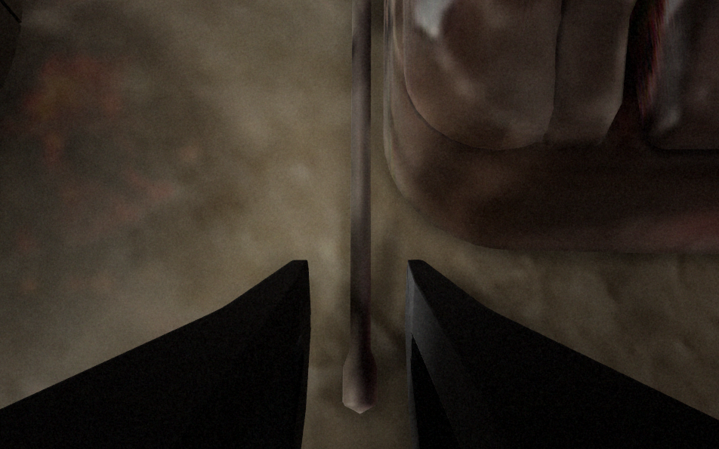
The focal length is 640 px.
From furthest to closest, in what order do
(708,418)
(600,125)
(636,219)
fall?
(636,219) > (600,125) > (708,418)

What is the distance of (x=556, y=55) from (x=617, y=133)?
0.02m

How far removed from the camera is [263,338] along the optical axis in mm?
72

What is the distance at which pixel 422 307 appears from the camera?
0.09 m

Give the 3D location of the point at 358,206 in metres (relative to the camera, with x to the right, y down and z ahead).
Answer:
(0.000, -0.003, 0.121)

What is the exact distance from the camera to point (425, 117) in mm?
100

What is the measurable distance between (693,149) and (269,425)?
0.08m

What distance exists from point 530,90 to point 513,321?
0.04 metres

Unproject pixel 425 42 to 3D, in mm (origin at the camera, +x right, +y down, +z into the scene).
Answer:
(10, -27, 94)

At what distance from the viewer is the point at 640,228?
0.12 m

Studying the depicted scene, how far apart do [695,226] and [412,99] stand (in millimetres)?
62

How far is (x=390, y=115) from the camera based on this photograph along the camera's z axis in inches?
5.08

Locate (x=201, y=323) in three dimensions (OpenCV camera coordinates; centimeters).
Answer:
(-1.8, 1.1, 7.3)

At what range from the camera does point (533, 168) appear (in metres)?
0.10

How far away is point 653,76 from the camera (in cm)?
9.5

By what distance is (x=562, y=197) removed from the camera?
109mm

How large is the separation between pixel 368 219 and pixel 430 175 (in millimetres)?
14

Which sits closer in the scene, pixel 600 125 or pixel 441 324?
pixel 441 324

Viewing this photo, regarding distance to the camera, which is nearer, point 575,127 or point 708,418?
point 708,418

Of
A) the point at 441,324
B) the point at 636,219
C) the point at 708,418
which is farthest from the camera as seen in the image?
the point at 636,219

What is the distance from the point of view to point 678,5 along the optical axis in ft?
0.29

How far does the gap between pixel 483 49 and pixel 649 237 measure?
6.1 centimetres

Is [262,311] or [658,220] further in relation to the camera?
[658,220]
